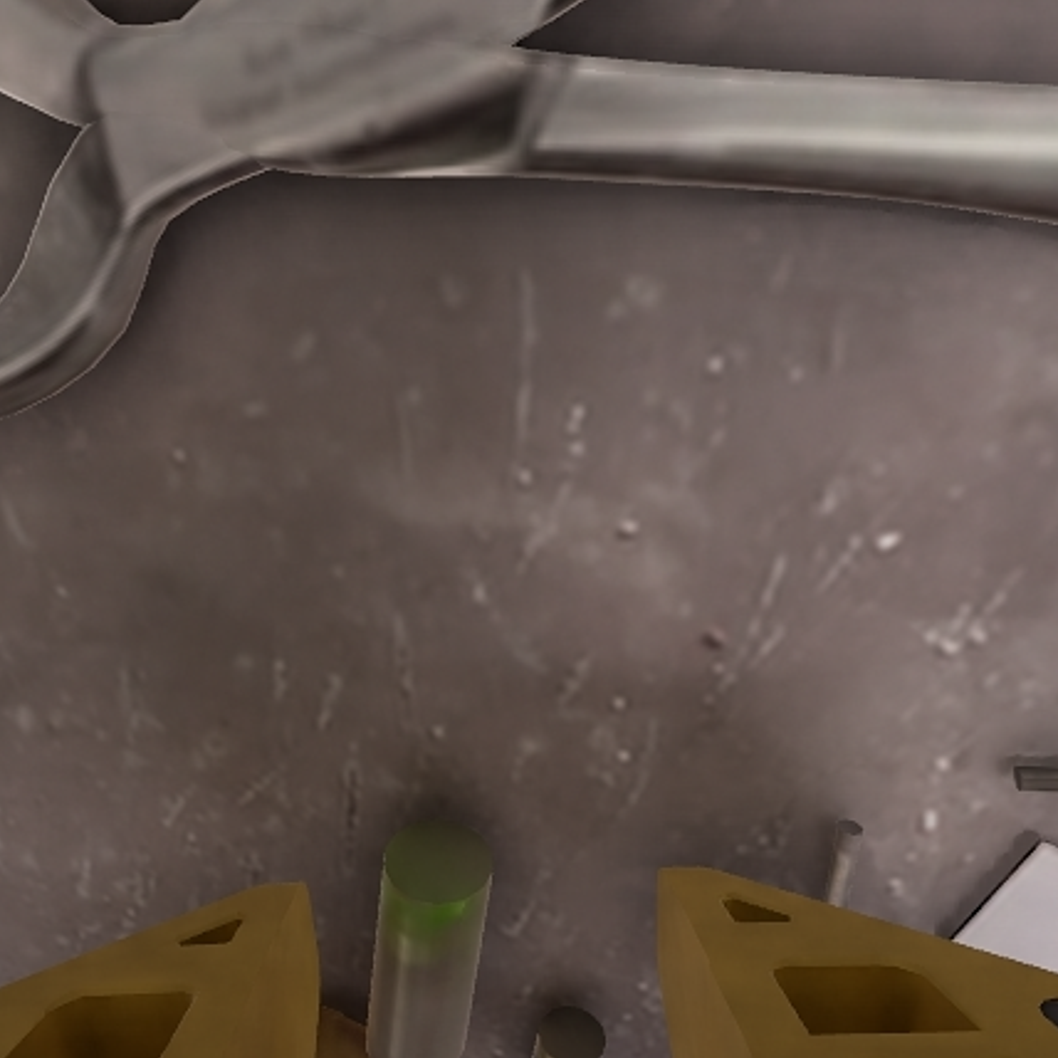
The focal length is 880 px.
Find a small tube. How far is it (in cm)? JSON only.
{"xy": [443, 881], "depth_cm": 8.8}
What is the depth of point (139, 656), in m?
0.096
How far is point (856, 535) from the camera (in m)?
0.079
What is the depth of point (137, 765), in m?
0.102
